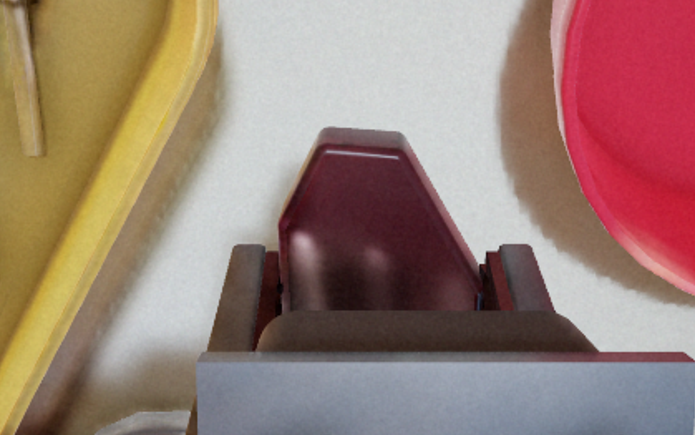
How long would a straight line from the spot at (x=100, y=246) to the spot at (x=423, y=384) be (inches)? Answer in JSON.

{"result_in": 5.2}

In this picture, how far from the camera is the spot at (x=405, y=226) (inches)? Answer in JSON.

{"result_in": 5.2}

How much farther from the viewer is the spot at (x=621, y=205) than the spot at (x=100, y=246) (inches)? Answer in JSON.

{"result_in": 2.2}

